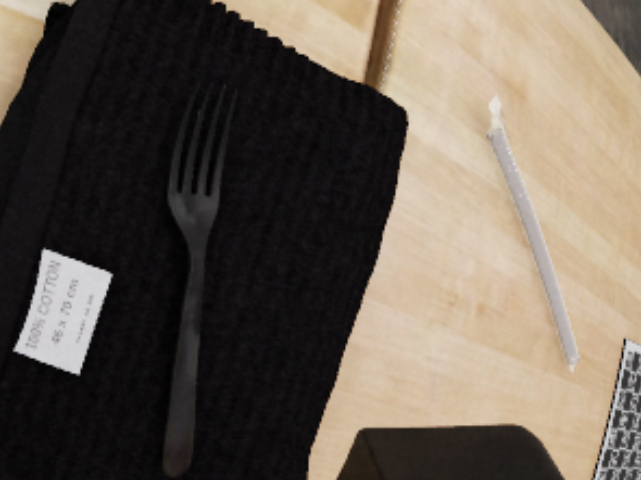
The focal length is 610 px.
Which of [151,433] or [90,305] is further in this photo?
[151,433]

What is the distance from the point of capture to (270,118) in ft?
0.826

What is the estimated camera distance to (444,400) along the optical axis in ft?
1.273

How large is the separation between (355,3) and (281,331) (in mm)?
204

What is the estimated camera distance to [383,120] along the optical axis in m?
0.276

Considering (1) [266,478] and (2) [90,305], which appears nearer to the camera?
(2) [90,305]

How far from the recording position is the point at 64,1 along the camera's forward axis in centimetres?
23.8

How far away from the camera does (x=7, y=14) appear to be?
0.729 feet

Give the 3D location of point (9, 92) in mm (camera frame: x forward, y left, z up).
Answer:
(224, 128, 64)

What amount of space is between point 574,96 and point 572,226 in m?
0.114

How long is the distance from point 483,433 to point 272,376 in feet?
0.668

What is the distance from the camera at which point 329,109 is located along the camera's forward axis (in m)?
0.260

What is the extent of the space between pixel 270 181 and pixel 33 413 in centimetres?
13.5

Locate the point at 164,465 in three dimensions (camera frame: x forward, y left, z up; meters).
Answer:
(0.228, 0.061, -0.092)

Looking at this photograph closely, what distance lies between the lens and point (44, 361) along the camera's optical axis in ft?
0.657

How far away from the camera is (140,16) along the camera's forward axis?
8.80 inches
